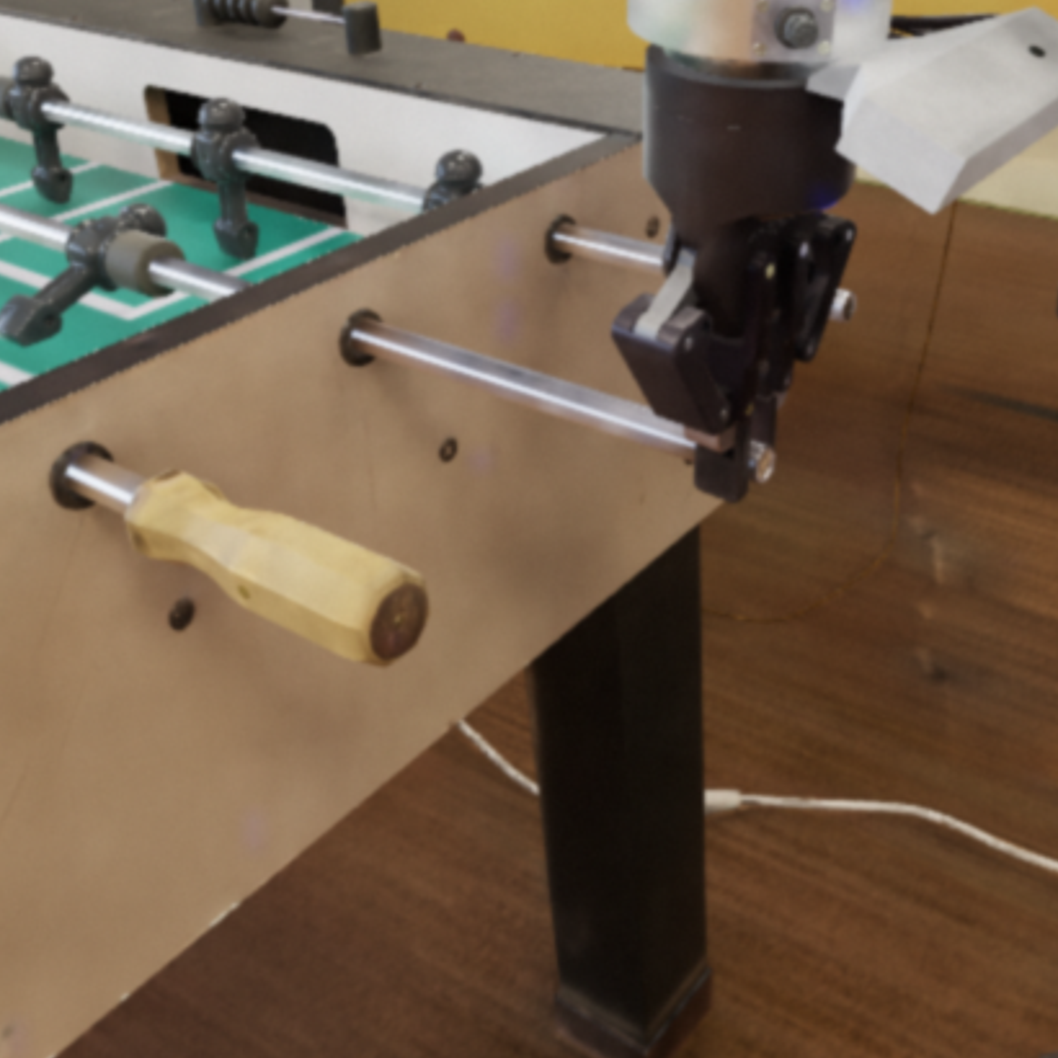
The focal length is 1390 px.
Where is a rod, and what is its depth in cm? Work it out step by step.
Location: (354, 605)
Edges: (227, 590), (262, 511)
Size in pixels = sqrt((262 - 227)^2 + (590 - 511)^2) = 86 px
Real size ≈ 2.9 cm
Distance = focal length * real size / size in pixels = 1390 * 2.9 / 86 = 46.9 cm
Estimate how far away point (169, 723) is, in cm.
61.3
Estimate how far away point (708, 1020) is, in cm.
127.1
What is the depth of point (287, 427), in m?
0.628
